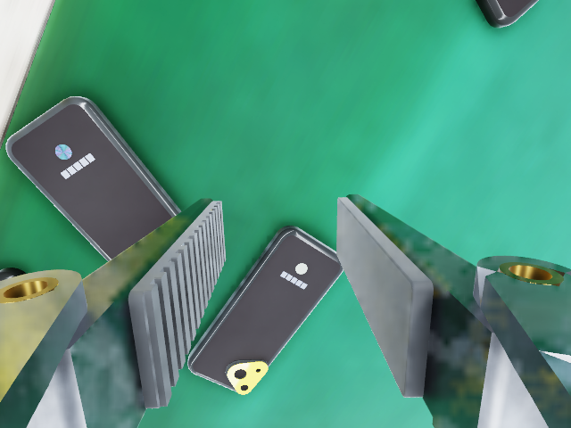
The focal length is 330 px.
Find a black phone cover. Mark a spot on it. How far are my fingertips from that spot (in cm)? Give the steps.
Where the fingertips would meet: at (280, 228), depth ≈ 11.0 cm
Black phone cover: at (102, 202), depth ≈ 16.7 cm
Forward = object depth − fingertip depth = 16.7 − 11.0 = 5.7 cm
Right of the fingertips ≈ -9.1 cm
Down from the fingertips ≈ -1.0 cm
Straight-line distance = √(forward² + right² + down²) = √(5.7² + (-9.1)² + (-1.0)²) = 10.8 cm
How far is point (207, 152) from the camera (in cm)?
17.6
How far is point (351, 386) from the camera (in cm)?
24.0
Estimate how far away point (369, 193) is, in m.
0.196
